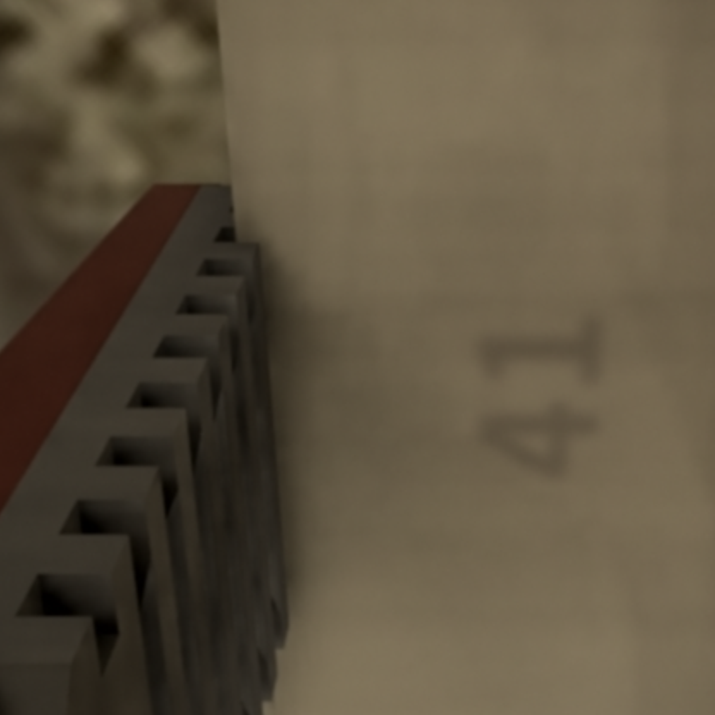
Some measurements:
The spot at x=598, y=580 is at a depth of 7 cm.
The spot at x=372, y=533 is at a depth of 7 cm.
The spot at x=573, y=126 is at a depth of 6 cm.
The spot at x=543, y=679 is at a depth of 7 cm.
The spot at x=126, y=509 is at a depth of 4 cm.
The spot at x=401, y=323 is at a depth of 6 cm.
